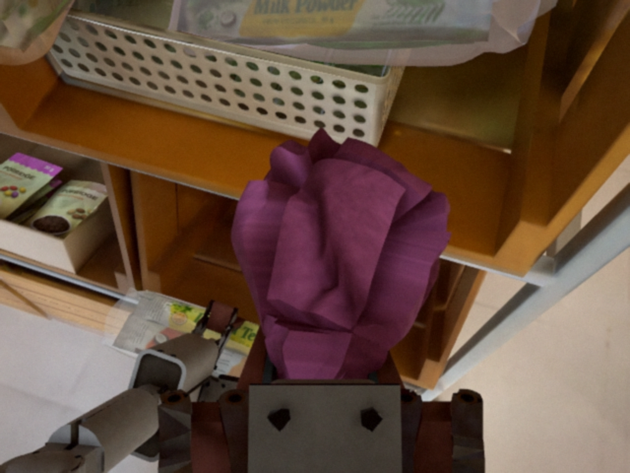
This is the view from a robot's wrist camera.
point-to-point distance the purple cloth seen at (350, 228)–the white perforated plastic basket seen at (144, 81): 33.3 centimetres
the porridge pouch seen at (25, 204) vs the white perforated plastic basket seen at (144, 81) nearer camera: The white perforated plastic basket
range to the surface at (307, 77): 36.7 centimetres
camera range to the purple cloth seen at (350, 228): 17.2 centimetres
additional distance the surface at (123, 12) beyond the surface at (168, 52): 6.9 centimetres
the surface at (344, 271) camera distance: 17.0 centimetres
